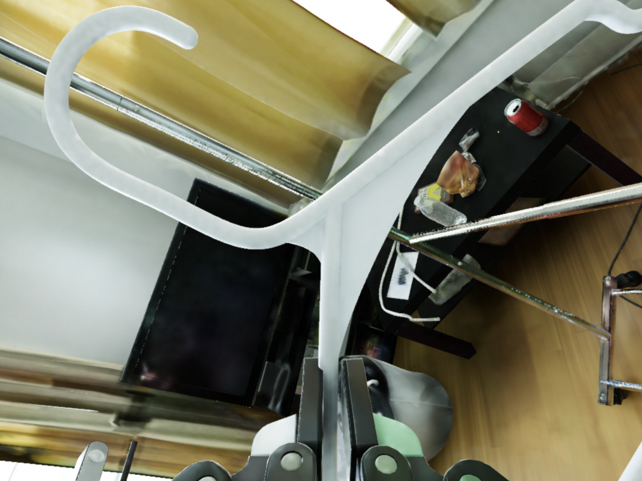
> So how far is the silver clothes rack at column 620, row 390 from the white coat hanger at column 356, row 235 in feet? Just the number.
4.3
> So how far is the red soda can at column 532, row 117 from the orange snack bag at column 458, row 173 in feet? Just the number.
0.9
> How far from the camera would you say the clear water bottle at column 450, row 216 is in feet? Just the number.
4.1
